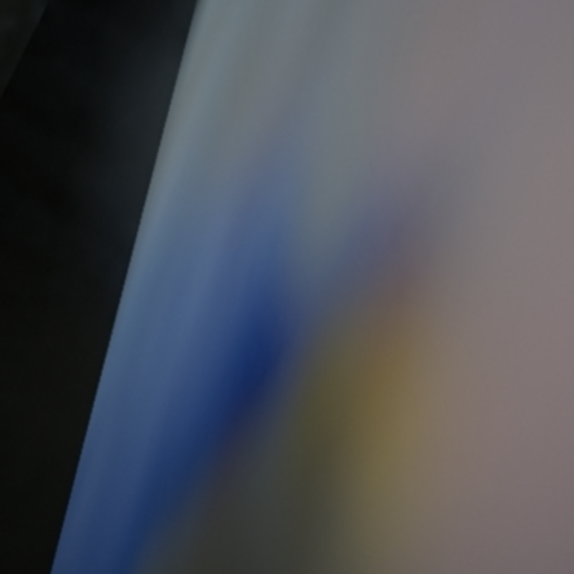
How far does the camera sit from pixel (406, 472)? -> 29.8 centimeters
Which is nearer to the camera, would you say: pixel (20, 425) or pixel (30, 201)? -> pixel (20, 425)
Tell me whether pixel (398, 536) is closer to the camera than pixel (314, 181). Reply YES or NO. -> YES
Which is at a greater distance from the camera, pixel (531, 258) or pixel (190, 179)? -> pixel (190, 179)
